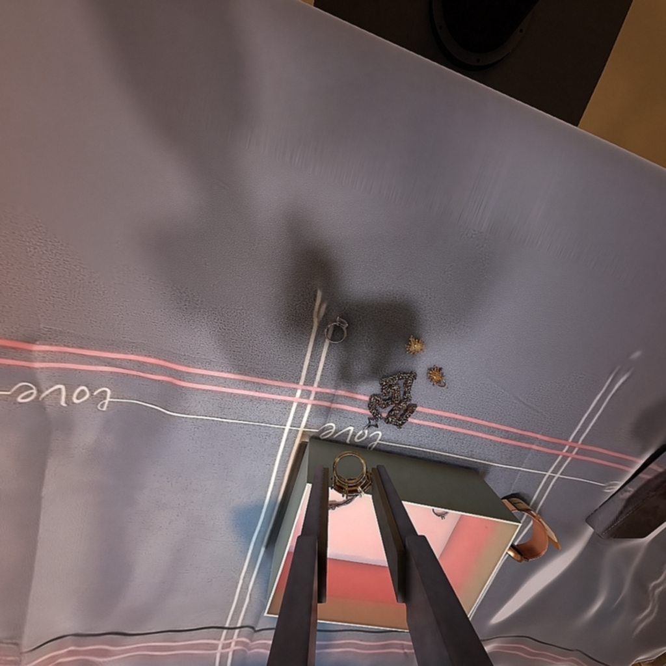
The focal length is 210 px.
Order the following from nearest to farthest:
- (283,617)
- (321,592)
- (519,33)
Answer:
(283,617), (321,592), (519,33)

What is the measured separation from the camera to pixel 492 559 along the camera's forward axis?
7.91 inches

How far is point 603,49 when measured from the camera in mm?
412

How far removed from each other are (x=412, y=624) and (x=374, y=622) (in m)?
0.239

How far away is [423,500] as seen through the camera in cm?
18.0

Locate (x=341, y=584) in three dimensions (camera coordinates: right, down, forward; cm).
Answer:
(0.9, 27.3, 22.6)

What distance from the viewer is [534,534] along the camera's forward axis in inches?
9.75

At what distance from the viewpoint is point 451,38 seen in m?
0.380

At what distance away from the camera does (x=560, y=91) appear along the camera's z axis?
0.424 metres

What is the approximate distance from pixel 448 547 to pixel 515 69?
82.1 centimetres

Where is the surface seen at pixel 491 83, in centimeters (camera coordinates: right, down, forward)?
(31.3, -49.4, 41.2)

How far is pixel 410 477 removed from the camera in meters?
0.201

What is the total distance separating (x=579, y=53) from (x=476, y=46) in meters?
0.232

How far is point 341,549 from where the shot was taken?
24.4 cm

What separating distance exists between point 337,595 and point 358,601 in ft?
0.074

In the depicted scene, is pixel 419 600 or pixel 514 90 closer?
pixel 419 600

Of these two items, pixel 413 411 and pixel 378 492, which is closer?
pixel 378 492

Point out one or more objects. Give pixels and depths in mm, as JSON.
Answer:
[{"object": "gold ring", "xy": [353, 488], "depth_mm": 117}, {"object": "watch", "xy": [535, 541], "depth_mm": 245}]
